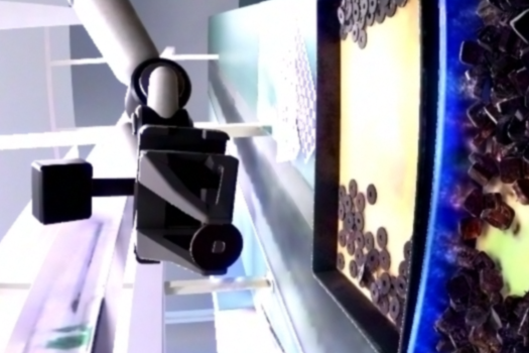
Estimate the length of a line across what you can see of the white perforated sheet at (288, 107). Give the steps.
True size ≈ 31.8 cm
Opposite edges: (288, 30), (288, 160)
Size in the image = 160 − 30 = 130 px
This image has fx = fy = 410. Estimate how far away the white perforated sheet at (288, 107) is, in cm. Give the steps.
Distance from the camera = focal length × true size ÷ size in the image = 410 × 31.8 ÷ 130 = 100.3 cm
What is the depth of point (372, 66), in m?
0.541
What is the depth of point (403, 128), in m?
0.467
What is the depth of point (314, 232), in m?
0.676
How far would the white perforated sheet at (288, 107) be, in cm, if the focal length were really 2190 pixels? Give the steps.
Distance from the camera = focal length × true size ÷ size in the image = 2190 × 31.8 ÷ 130 = 535.7 cm
